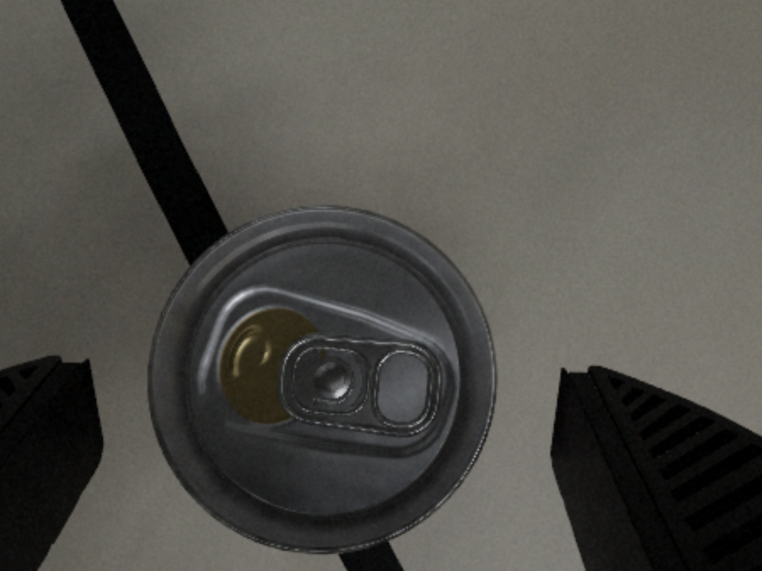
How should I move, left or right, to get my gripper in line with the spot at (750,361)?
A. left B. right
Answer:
B.
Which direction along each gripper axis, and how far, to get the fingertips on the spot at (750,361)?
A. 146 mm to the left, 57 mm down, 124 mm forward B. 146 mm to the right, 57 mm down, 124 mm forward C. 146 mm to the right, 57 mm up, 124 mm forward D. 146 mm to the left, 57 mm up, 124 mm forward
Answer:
B.
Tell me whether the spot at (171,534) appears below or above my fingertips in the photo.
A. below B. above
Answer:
A.
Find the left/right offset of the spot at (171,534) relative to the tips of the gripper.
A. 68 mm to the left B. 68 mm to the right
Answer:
A.
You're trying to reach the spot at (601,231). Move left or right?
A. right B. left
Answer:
A.
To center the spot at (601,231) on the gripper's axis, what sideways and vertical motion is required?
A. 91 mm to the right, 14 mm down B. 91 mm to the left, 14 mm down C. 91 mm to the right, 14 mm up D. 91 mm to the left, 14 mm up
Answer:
A.
